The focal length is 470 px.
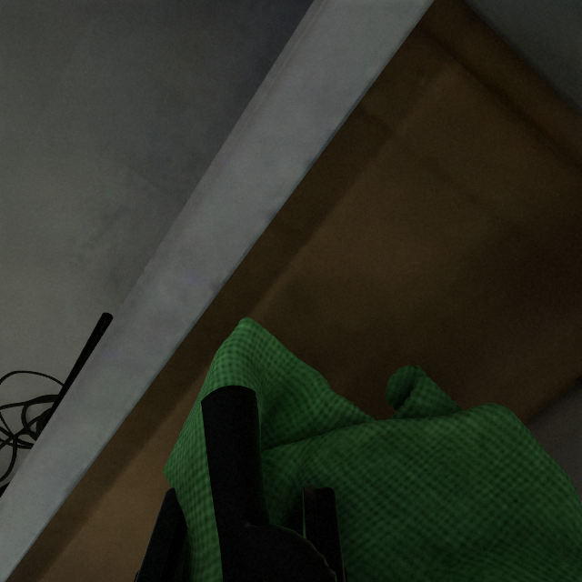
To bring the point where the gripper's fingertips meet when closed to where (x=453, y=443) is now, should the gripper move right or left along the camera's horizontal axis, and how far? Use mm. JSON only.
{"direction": "right", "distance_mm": 49}

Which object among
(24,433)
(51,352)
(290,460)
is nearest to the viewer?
(290,460)

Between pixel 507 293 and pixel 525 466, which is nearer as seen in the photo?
pixel 525 466

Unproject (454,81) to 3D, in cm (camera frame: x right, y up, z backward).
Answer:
(4.3, 5.5, -12.3)

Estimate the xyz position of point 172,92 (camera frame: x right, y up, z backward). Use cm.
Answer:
(-14.8, 24.7, -58.9)

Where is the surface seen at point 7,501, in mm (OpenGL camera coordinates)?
(-64, -47, -106)

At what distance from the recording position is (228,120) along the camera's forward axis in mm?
600

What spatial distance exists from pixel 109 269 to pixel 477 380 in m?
0.628

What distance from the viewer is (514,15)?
0.299ft

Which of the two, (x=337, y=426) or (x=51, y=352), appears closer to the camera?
(x=337, y=426)

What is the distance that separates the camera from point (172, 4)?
0.546m

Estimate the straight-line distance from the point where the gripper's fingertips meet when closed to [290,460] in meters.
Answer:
0.015

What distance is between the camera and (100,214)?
26.30 inches

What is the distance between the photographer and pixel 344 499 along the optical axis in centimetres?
11.2

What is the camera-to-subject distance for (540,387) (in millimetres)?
192

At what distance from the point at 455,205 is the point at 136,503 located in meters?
0.179

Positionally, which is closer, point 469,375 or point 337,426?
point 337,426

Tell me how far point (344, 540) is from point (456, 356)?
9.2 centimetres

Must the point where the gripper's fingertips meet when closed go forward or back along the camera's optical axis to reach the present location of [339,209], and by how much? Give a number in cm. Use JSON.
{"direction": "forward", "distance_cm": 3.3}

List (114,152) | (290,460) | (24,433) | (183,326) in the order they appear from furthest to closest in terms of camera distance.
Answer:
1. (24,433)
2. (114,152)
3. (290,460)
4. (183,326)

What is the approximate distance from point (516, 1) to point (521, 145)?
0.186 feet

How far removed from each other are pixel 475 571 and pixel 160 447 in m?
0.126

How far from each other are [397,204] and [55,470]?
4.44 inches

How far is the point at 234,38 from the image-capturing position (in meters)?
0.558

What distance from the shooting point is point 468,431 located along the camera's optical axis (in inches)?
4.59

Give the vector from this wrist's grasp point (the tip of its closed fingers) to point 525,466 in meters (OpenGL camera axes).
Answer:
(0.067, 0.008, -0.008)

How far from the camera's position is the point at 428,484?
0.380 ft
